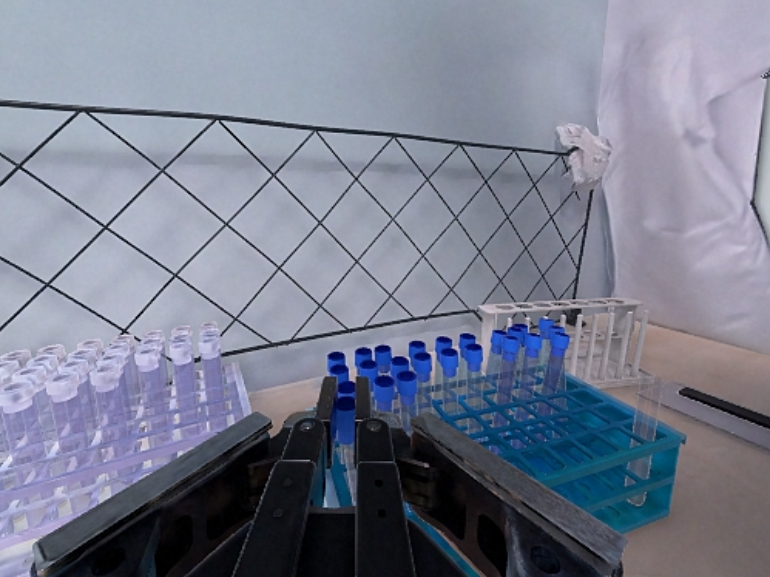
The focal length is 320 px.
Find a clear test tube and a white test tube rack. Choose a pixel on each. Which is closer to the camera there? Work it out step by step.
Clear test tube: pixel (648, 432), depth ~ 22.3 cm
White test tube rack: pixel (593, 366), depth ~ 44.0 cm
Comparison: 22.3 < 44.0
Closer: clear test tube
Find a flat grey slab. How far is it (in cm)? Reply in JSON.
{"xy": [724, 414], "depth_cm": 34.0}
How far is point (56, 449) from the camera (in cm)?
21.7
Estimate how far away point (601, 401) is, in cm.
26.8
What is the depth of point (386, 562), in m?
0.065
